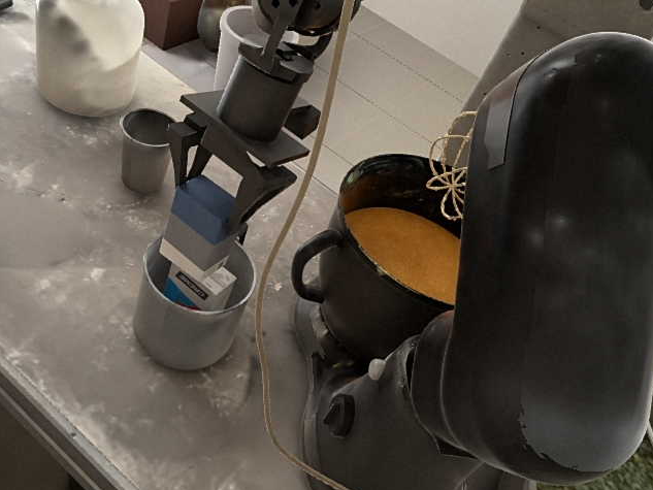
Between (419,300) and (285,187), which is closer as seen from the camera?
(285,187)

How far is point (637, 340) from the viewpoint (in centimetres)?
41.9

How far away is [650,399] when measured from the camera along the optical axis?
0.432 meters

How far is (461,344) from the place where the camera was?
18.37 inches

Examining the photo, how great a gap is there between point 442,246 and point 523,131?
13.79 inches

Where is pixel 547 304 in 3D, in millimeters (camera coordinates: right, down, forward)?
(138, 38, 417)

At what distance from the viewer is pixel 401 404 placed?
557 millimetres

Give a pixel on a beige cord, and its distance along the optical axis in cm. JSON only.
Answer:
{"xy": [344, 29], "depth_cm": 26.5}

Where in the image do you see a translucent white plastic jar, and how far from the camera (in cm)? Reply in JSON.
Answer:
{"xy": [69, 71], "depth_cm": 88.8}

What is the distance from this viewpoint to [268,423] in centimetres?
44.9

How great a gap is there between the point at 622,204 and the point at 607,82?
79mm

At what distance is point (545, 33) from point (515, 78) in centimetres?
62.0

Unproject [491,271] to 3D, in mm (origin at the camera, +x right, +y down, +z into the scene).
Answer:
(112, 19, 451)

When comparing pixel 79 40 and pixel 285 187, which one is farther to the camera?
pixel 79 40

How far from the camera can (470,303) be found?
18.41 inches

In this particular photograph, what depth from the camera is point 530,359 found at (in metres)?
0.415

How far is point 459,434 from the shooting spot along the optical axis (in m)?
0.467

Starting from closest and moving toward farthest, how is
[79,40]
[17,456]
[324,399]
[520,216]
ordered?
[520,216]
[324,399]
[79,40]
[17,456]

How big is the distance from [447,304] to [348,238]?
11.5 cm
